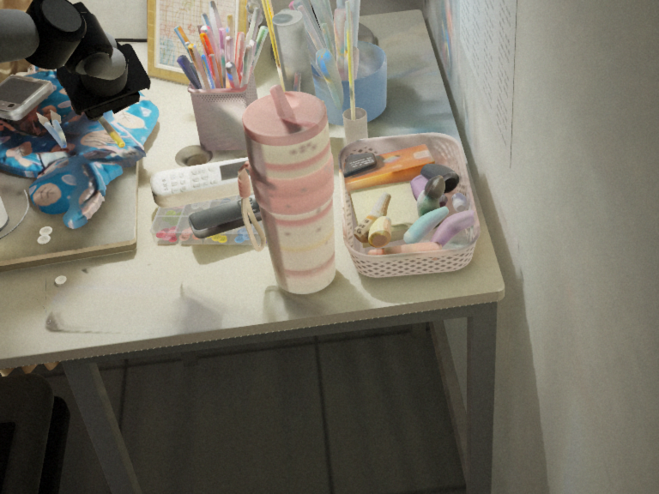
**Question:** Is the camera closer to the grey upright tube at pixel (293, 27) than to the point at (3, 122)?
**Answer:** Yes

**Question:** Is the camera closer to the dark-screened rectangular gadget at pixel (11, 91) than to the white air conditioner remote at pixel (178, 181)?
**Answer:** No

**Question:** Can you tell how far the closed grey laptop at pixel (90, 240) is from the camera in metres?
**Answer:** Around 1.19 metres.

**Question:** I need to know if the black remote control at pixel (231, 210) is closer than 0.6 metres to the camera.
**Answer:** No

